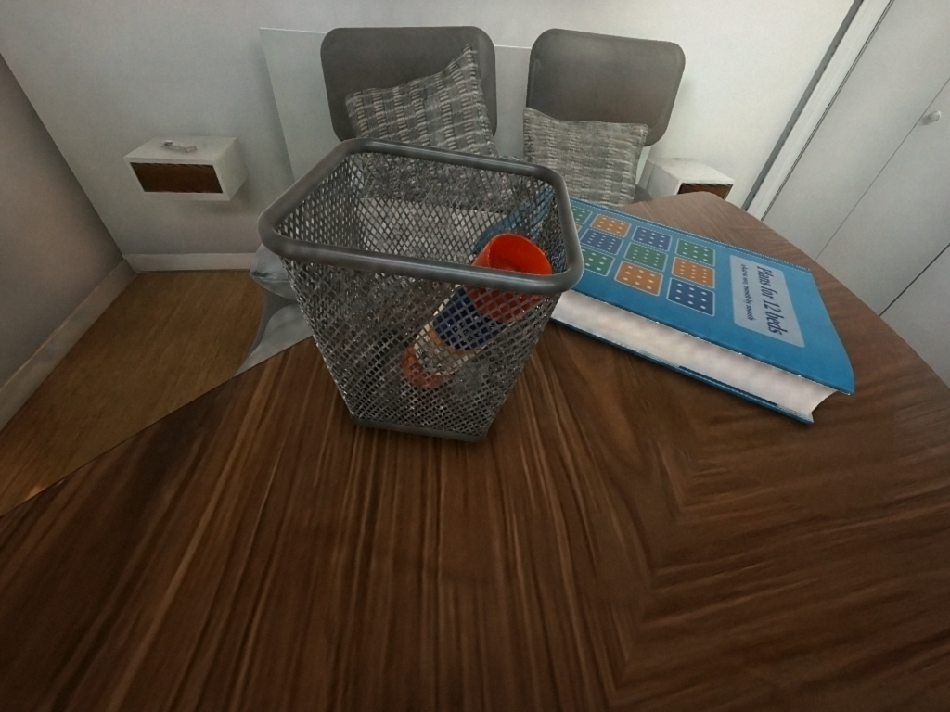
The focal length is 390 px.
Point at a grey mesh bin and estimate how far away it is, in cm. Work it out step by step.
Position in the image: (416, 404)
Edges: (391, 430), (436, 147)
Size in the image = sqrt((436 - 391)^2 + (430 - 147)^2) = 287 px
Real size ≈ 13.3 cm
Distance = focal length * real size / size in the image = 390 * 13.3 / 287 = 18.1 cm
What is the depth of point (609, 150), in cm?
148.1
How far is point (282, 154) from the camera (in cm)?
172.5
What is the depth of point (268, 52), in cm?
145.2
